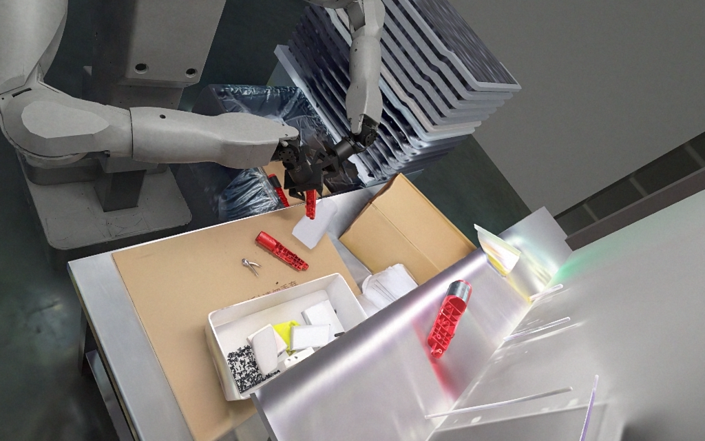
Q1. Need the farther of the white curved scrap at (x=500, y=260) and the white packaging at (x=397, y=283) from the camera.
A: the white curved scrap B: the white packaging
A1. B

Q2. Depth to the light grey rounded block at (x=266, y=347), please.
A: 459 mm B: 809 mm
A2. B

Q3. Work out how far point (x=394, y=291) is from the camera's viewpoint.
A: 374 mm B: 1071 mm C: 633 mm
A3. B

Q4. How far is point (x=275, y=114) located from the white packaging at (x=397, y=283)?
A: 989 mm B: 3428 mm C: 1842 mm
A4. A

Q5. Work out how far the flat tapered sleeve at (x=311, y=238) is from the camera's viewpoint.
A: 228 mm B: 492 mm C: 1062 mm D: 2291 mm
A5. C

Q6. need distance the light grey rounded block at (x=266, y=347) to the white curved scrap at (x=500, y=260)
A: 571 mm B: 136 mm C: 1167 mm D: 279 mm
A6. A

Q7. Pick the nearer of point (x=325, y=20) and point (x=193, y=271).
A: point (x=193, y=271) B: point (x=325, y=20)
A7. A

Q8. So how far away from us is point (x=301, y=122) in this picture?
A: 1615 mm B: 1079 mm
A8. A

